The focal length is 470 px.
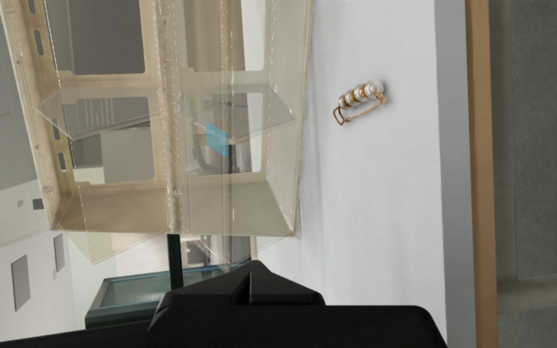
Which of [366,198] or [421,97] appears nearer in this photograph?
[421,97]

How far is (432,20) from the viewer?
22.2cm

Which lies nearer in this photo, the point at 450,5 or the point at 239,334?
the point at 239,334

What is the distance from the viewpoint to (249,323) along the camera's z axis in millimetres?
113

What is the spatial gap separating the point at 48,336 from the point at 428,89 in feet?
5.482

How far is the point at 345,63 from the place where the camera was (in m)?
0.328

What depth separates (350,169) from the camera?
1.096 ft

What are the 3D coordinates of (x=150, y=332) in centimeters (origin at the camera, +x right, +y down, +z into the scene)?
(-3.0, 3.7, 11.0)

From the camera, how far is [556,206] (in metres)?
1.010

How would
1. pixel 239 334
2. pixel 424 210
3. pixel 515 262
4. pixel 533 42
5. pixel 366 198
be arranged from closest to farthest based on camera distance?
pixel 239 334, pixel 424 210, pixel 366 198, pixel 515 262, pixel 533 42

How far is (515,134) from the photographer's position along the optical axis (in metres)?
1.111

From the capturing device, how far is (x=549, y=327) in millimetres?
1054

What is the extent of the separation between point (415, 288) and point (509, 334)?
1113 mm

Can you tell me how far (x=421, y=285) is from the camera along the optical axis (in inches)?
9.87

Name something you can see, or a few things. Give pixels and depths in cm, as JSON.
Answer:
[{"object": "pearl brooch", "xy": [349, 100], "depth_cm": 30.0}]

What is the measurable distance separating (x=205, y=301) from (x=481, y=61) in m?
0.187

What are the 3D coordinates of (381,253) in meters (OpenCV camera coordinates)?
(0.065, 0.050, 0.296)

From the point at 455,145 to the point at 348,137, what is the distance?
11.4cm
